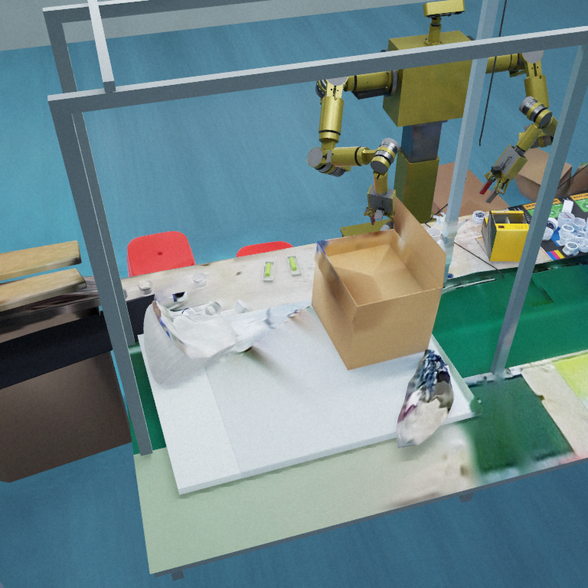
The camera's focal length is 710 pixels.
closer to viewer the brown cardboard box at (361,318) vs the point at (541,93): The brown cardboard box at (361,318)
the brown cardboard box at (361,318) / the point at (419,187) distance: 1.18 meters
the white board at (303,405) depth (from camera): 2.08 meters
